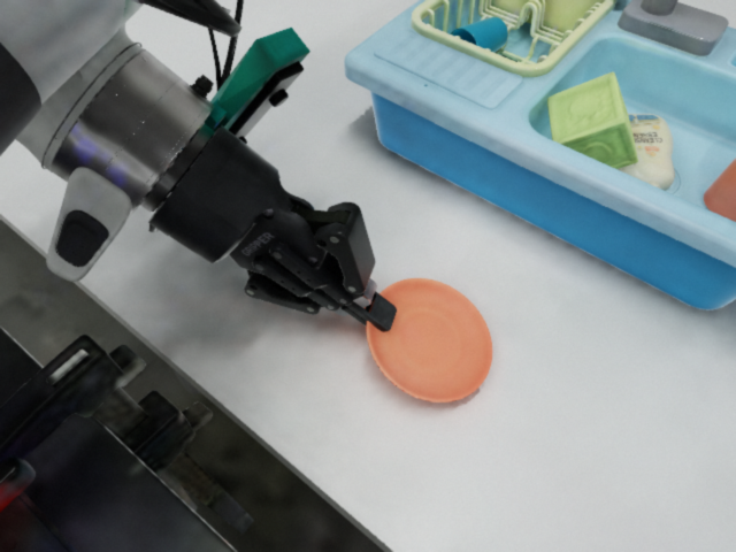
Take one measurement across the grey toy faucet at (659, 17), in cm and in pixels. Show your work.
Physical span ≈ 8.4 cm
Edge pixels: (626, 6), (720, 39)
Span in pixels = √((720 - 626)² + (39 - 6)²) = 100 px
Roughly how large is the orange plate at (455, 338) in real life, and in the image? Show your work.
Physical span ≈ 7.8 cm
Edge pixels: (392, 323), (489, 367)
Span in pixels = √((489 - 392)² + (367 - 323)²) = 107 px
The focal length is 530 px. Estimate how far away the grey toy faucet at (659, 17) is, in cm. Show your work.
Depth = focal length · physical span / span in pixels = 530 · 8.4 / 100 = 44.5 cm
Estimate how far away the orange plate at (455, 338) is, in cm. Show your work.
Depth = focal length · physical span / span in pixels = 530 · 7.8 / 107 = 38.6 cm
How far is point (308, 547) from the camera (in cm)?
99.9
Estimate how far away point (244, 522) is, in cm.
54.6
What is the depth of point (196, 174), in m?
0.295
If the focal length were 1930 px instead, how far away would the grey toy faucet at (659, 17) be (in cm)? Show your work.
Depth = focal length · physical span / span in pixels = 1930 · 8.4 / 100 = 162.1 cm
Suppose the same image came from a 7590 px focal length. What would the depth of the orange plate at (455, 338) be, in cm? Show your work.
Depth = focal length · physical span / span in pixels = 7590 · 7.8 / 107 = 553.3 cm
